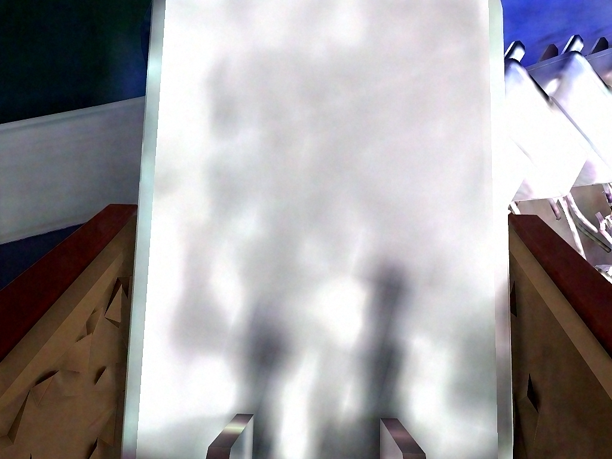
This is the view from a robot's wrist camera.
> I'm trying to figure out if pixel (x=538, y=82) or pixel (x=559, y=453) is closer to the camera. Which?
pixel (x=559, y=453)
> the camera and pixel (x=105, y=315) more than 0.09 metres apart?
nope
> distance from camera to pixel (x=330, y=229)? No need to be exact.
around 0.06 metres
